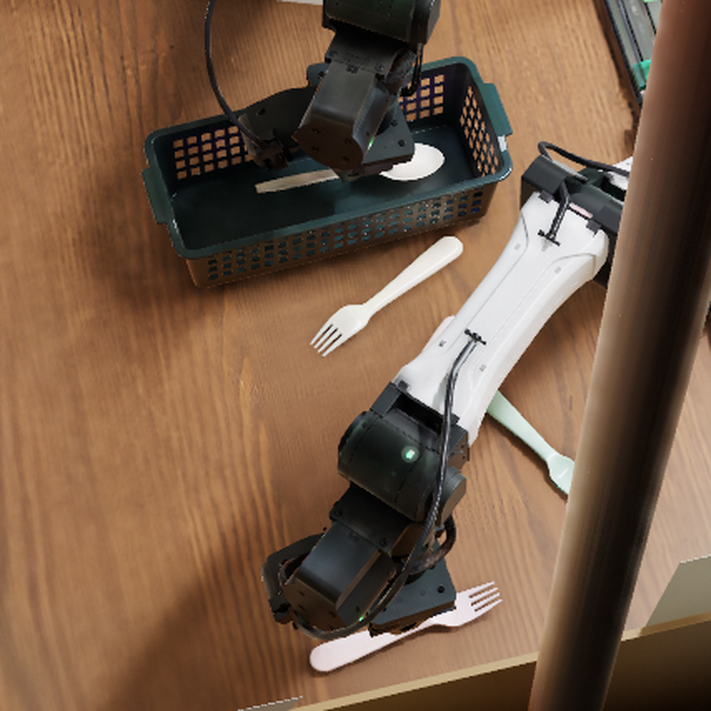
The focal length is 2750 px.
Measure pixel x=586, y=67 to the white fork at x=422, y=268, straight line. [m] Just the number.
0.26

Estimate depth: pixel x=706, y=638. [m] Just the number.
1.59

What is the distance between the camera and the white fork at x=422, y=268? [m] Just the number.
2.33

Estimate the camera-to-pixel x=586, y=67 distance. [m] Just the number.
2.44

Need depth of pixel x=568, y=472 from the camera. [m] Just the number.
2.26

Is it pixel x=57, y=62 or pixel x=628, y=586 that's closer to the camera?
pixel x=628, y=586

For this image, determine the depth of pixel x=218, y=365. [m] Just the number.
2.30

